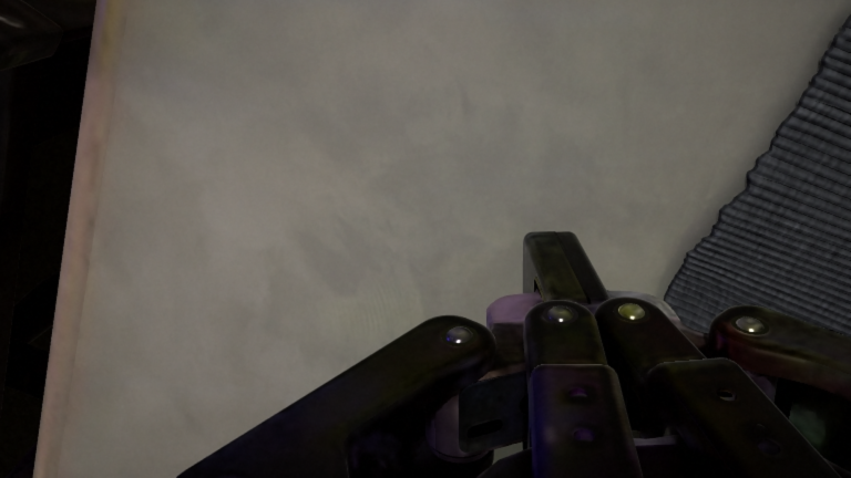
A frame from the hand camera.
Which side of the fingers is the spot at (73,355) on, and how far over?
left by 6.2 inches
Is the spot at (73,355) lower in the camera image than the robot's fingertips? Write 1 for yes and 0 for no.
1
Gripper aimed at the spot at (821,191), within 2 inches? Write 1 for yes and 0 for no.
0
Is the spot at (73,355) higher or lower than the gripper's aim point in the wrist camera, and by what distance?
down by 2.9 inches
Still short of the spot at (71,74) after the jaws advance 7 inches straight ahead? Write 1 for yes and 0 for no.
1
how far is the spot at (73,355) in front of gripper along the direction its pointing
3.2 inches
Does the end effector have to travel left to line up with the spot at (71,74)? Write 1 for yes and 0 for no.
1
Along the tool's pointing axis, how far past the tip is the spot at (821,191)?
2.0 inches
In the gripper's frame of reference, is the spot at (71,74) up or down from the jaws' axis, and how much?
down by 0.7 inches
